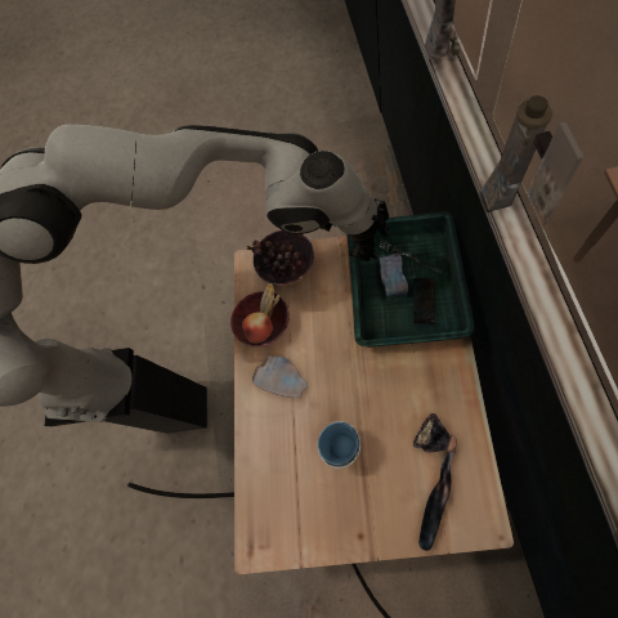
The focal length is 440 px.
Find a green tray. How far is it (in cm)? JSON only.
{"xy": [372, 326], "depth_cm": 111.1}
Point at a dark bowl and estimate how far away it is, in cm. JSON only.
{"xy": [307, 258], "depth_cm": 117.4}
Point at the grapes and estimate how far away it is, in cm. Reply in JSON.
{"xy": [287, 252], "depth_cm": 115.7}
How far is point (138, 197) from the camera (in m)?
0.655
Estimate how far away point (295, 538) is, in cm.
95.6
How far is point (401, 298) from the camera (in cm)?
113.2
